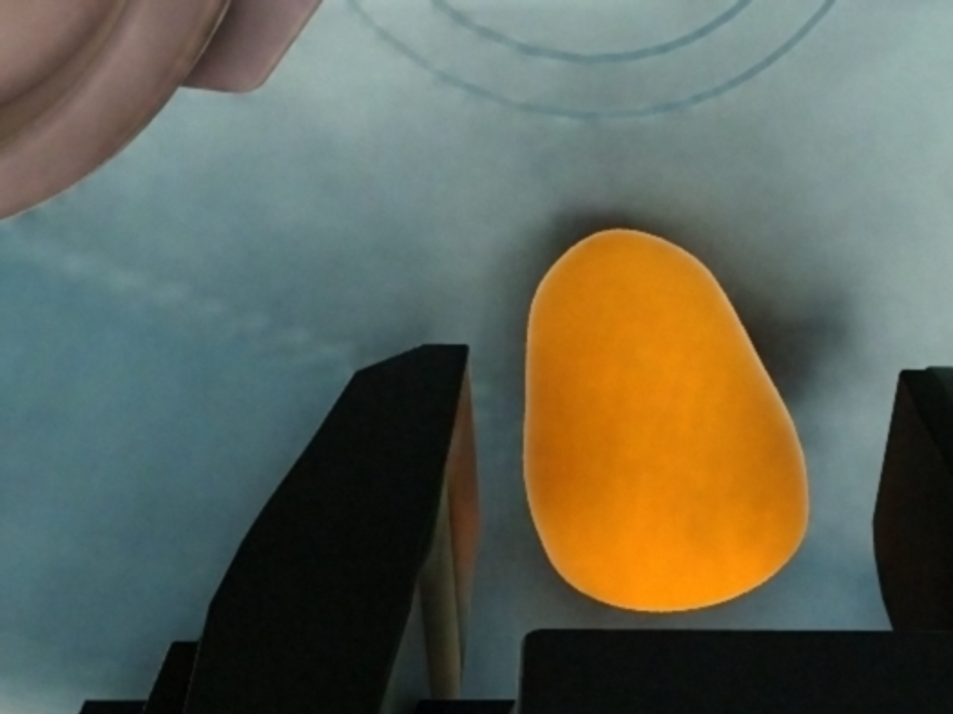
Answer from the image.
[INFO] the surface at 850,530 lateral offset from jaws: Right by 3 cm.
[INFO] required lateral move for the surface at 93,414: Left.
[INFO] the surface at 17,356 offset from the fingertips along pointing direction: 1 cm.
[INFO] the surface at 850,530 forward distance from tips along the tool axis: 3 cm.
[INFO] the surface at 17,356 lateral position vs fingertips: Left by 7 cm.
